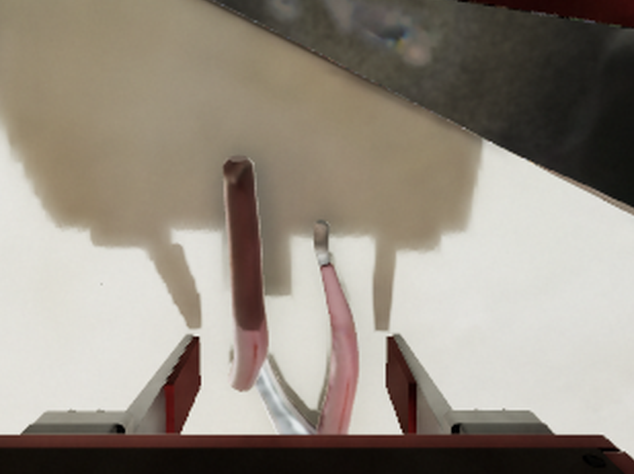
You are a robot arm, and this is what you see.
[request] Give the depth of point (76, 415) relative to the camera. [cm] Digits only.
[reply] 12.9
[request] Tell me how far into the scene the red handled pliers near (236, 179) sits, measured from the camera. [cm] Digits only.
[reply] 16.8
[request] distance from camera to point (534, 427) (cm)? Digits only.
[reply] 12.8
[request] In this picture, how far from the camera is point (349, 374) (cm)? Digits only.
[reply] 22.1
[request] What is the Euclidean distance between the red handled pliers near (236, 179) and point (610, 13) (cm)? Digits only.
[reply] 61.7
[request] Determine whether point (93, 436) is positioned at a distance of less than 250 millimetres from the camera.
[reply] yes
